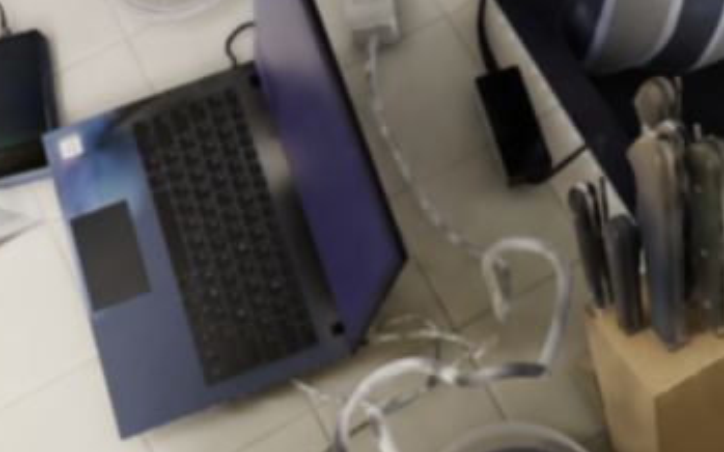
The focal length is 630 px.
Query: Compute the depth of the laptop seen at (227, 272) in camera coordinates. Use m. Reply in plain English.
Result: From the viewpoint of this photo, the laptop seen at (227, 272) is 0.630 meters away.
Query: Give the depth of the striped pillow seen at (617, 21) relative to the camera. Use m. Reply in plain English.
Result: Seen from the camera, the striped pillow seen at (617, 21) lies at a depth of 0.895 meters.
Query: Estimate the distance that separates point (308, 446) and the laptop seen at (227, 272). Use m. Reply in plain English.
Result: In the real scene, point (308, 446) and the laptop seen at (227, 272) are separated by 0.183 meters, point to point.
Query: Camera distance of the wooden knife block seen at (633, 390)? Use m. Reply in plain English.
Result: The camera is separated from the wooden knife block seen at (633, 390) by 0.382 meters.
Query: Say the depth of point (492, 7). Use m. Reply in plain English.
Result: The camera depth at point (492, 7) is 0.696 meters.
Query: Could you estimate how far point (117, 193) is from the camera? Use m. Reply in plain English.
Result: From the lens, point (117, 193) is about 0.682 meters away.
